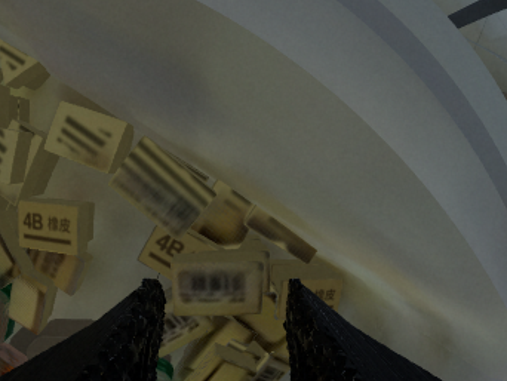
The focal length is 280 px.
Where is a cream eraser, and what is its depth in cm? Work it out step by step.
Pixel: (209, 294)
Edges: (172, 283), (263, 283)
Size in pixels = 263 − 172 = 91 px
Real size ≈ 3.1 cm
Depth = focal length × real size / size in pixels = 280 × 3.1 / 91 = 9.5 cm
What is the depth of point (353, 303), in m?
0.114
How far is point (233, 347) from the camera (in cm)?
11.8
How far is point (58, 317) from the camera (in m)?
0.133
